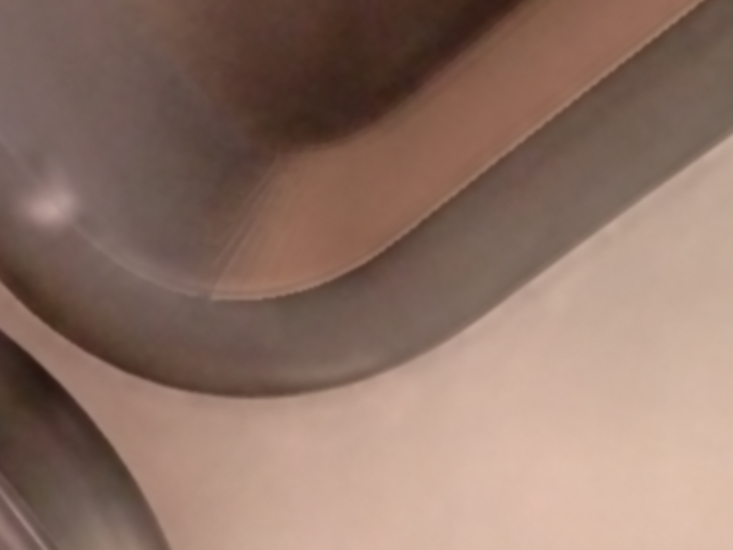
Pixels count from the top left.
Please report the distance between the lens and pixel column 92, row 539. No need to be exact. 4 inches
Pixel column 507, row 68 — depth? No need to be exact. 7 inches
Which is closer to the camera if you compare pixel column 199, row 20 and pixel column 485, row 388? Pixel column 485, row 388
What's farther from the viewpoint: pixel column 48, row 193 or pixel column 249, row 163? Pixel column 249, row 163
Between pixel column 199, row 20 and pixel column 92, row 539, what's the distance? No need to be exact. 5 inches
